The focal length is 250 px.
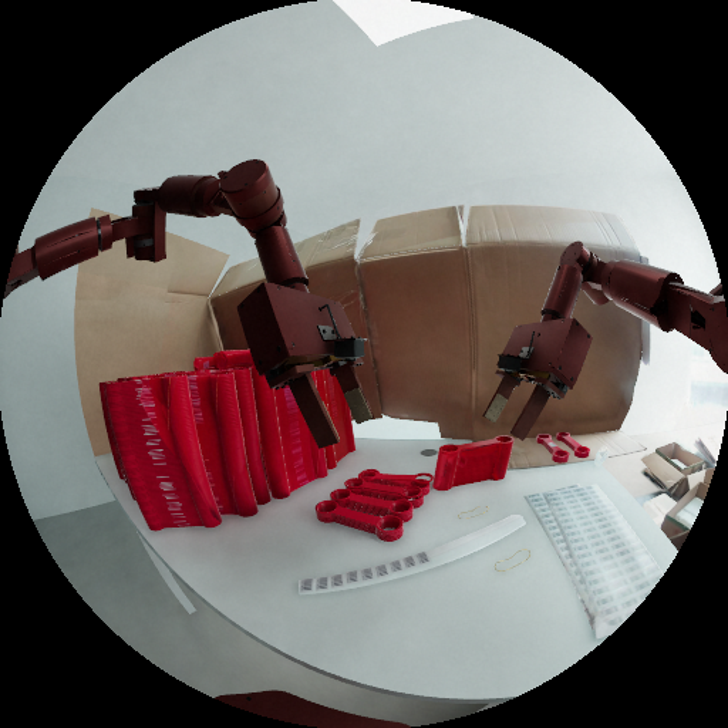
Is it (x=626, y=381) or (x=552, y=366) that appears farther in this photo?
(x=626, y=381)

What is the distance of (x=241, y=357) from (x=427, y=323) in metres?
0.408

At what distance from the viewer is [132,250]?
0.299 meters

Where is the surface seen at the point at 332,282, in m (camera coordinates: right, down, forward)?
(-0.081, -0.207, 0.614)

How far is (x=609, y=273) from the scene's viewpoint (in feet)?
0.656

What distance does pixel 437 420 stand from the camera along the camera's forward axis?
0.659 metres

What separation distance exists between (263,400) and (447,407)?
451 mm

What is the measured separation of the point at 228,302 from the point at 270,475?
646 millimetres

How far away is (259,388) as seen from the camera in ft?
1.366

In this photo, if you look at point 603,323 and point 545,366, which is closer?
point 545,366

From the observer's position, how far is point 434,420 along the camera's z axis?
0.662 m

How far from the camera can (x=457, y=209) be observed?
20.57 inches

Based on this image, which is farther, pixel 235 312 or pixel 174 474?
pixel 235 312

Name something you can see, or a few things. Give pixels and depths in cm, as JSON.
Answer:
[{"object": "white barcode label strip", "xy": [329, 585], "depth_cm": 21.3}, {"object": "red wrench", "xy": [371, 521], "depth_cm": 32.0}, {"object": "white barcode label sheets", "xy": [586, 511], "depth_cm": 23.2}]

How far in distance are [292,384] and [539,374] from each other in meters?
0.273

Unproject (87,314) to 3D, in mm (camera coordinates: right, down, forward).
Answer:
(-839, -149, 421)

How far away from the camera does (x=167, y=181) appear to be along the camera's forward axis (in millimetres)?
228

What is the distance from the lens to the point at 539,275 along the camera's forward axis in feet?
1.395
